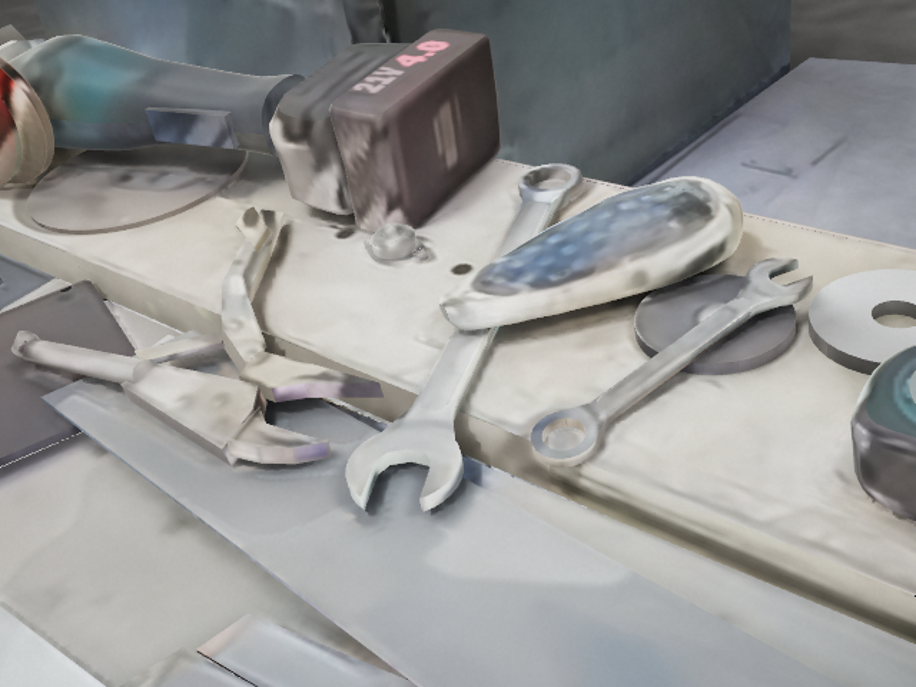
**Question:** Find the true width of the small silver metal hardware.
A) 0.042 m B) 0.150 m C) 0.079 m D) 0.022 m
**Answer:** D) 0.022 m

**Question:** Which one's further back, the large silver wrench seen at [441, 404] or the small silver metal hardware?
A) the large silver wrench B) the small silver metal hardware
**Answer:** B) the small silver metal hardware

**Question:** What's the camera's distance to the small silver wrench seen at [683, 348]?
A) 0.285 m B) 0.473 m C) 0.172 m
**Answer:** B) 0.473 m

